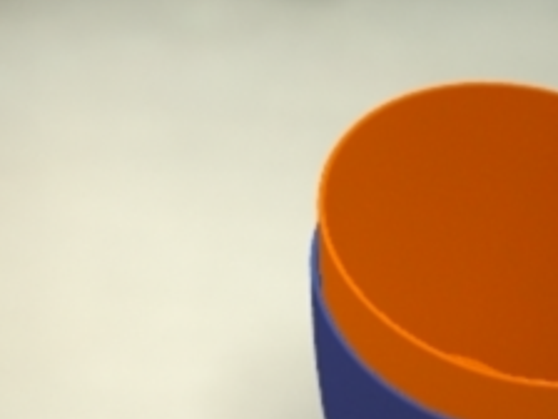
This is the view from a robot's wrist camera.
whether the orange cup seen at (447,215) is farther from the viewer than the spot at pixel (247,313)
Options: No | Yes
No
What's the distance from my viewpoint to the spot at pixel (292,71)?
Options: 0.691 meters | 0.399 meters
0.399 meters
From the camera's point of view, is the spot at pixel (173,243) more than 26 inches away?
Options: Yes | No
No
